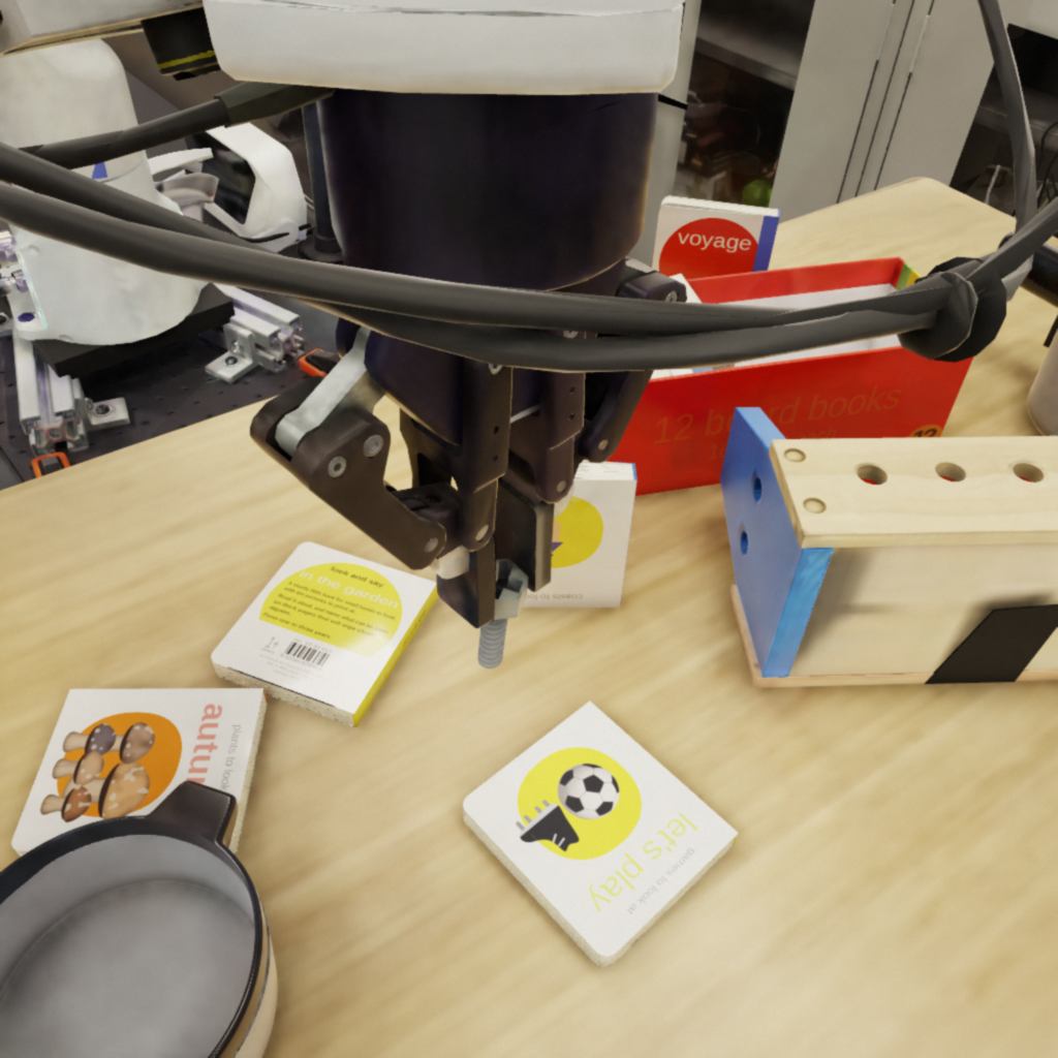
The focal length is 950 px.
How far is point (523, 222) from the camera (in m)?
0.19
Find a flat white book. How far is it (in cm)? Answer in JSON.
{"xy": [317, 598], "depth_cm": 54.6}
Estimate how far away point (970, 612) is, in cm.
48.9
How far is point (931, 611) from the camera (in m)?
0.49
